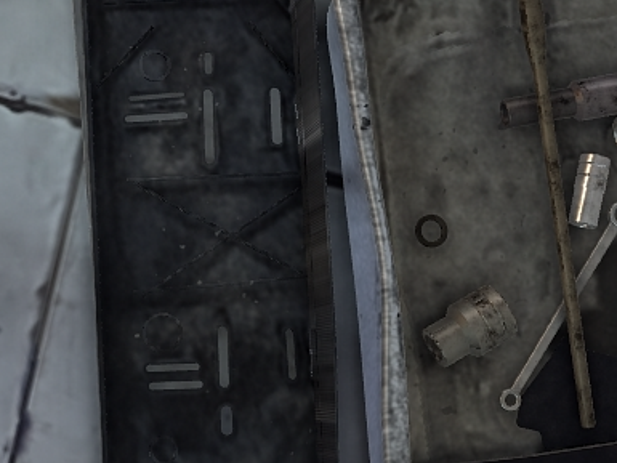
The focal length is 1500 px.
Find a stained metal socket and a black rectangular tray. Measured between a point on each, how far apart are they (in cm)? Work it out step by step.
Stained metal socket: at (471, 326), depth ≈ 78.1 cm
Black rectangular tray: at (252, 252), depth ≈ 79.8 cm
Difference in the image plane ≈ 12.0 cm
Depth difference = 79.8 - 78.1 = 1.7 cm
Distance = √(difference in the image plane² + depth difference²) = √(12.0² + 1.7²) = 12.1 cm
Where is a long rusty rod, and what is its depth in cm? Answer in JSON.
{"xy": [571, 303], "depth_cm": 80.7}
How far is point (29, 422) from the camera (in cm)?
77.4
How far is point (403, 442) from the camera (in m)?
0.736
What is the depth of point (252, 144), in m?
0.805
